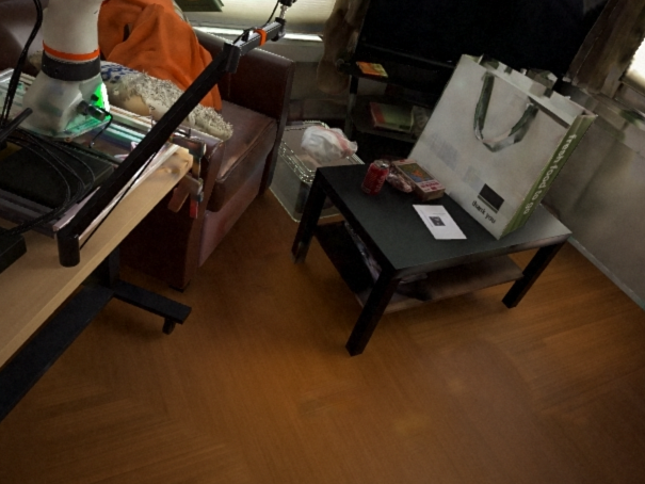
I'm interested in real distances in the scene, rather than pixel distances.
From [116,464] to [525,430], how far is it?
53.53 inches

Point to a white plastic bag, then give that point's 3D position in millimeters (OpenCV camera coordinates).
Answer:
[319, 149], at (-14, -404, 2262)

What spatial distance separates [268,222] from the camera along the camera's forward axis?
2370 millimetres

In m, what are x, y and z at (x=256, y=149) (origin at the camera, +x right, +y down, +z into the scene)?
(-0.252, -0.352, 1.967)

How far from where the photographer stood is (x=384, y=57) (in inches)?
99.98

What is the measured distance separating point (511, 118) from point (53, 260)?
1469 mm

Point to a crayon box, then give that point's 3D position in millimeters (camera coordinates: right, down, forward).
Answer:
[431, 188], at (408, -202, 1947)

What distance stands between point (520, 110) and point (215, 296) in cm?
126.9

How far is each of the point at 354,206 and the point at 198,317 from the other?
69.1 centimetres

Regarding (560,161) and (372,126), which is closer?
(560,161)

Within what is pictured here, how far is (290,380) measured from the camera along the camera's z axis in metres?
1.766

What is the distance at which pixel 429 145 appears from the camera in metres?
2.061

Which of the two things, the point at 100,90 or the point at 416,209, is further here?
the point at 416,209

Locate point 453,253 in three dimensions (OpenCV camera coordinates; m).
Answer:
(0.444, 0.038, 1.755)

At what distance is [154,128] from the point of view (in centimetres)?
89.0

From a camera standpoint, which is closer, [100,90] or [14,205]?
[14,205]

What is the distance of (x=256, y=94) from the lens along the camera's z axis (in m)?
2.128

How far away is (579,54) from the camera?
253.0 centimetres

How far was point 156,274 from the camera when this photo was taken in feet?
6.120
